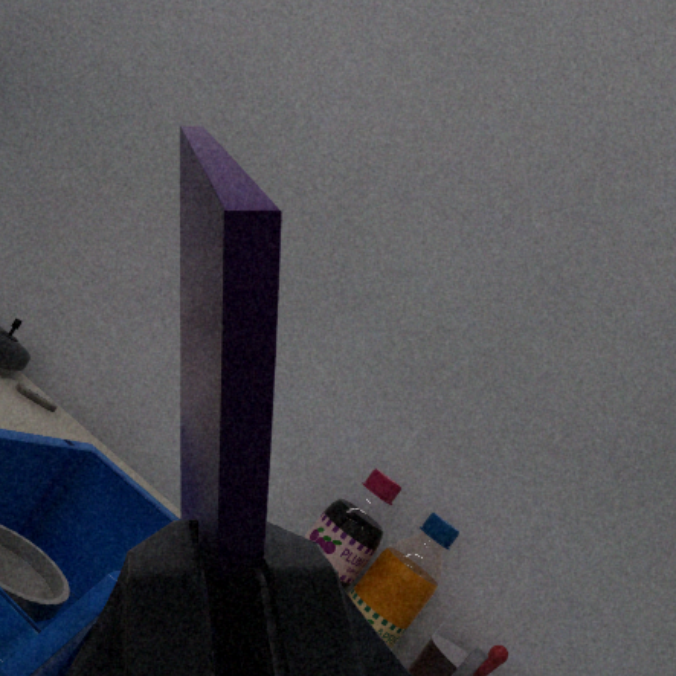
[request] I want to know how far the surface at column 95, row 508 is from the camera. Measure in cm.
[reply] 43.7cm
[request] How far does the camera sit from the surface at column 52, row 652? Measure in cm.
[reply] 26.7cm
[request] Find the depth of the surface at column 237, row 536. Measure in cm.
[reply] 7.6cm
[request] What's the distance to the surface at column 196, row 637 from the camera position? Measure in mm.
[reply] 64mm
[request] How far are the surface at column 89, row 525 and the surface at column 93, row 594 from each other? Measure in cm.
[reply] 15.5cm
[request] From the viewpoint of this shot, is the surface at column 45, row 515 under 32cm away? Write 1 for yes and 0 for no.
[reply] 0
